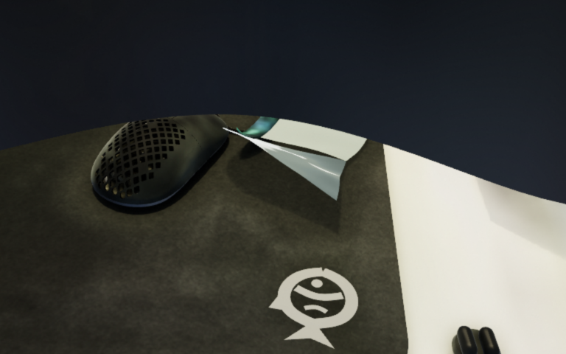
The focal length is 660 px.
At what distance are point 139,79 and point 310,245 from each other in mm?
181

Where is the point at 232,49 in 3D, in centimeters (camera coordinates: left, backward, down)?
(2.3, -29.4, -5.7)

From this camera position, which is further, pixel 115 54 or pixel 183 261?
pixel 183 261

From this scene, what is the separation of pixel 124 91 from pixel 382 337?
7.79 inches

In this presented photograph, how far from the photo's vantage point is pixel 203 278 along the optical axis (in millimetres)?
403

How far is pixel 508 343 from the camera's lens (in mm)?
378

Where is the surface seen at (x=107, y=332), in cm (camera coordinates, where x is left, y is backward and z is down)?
(9.8, -36.8, 8.7)

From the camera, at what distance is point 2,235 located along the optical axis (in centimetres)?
42.4

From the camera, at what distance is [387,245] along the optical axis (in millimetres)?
433

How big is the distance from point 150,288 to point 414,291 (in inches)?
6.34

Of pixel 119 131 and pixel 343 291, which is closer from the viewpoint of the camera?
pixel 343 291

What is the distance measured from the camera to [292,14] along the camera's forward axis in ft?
0.923

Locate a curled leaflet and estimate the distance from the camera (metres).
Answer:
(304, 135), 0.513 metres

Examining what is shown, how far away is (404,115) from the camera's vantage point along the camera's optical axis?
0.933 feet

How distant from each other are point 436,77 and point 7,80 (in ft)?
0.571

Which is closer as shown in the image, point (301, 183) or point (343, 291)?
point (343, 291)

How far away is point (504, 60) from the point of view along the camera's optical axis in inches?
9.86

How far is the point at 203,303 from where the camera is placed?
387 mm
